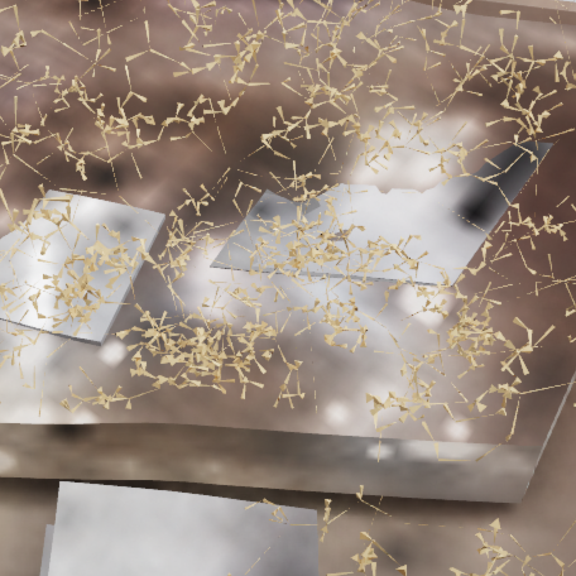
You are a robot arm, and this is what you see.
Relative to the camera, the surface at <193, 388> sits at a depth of 9.7 inches.
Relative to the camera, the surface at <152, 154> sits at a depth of 11.4 inches.
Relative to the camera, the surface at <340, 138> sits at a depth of 11.7 inches.
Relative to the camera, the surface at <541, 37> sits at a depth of 12.7 inches.
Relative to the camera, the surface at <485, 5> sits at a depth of 14.9 inches.
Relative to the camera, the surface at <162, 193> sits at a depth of 11.0 inches.
